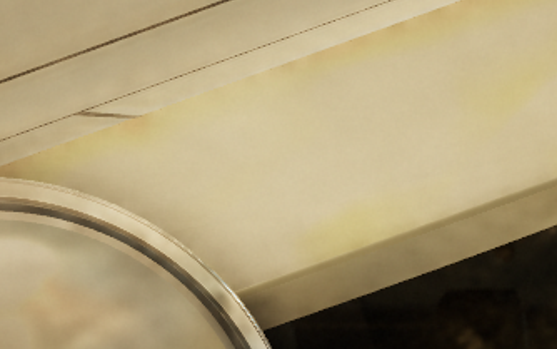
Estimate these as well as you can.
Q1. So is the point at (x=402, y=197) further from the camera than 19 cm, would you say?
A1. No

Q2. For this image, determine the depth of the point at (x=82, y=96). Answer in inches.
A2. Approximately 3.6 in.

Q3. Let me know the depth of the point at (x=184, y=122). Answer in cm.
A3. I'd estimate 13.9 cm.

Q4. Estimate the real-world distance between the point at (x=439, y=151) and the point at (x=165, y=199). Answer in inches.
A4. Just about 2.0 in.

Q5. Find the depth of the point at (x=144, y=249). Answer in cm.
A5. It's about 11.6 cm away.

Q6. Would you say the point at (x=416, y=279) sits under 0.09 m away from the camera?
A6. No

